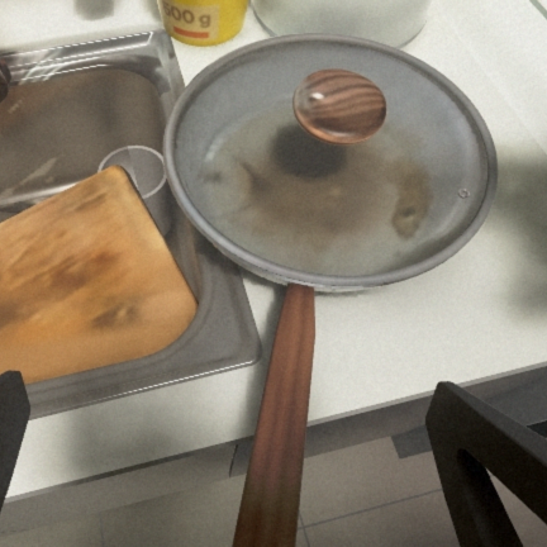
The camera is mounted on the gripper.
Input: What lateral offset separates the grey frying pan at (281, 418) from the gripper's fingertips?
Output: 3.0 centimetres right.
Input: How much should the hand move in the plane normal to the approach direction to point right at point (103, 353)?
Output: 11.5 centimetres left and 20.0 centimetres down.
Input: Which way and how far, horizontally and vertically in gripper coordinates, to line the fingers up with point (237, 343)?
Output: 0.9 centimetres right and 13.4 centimetres down.
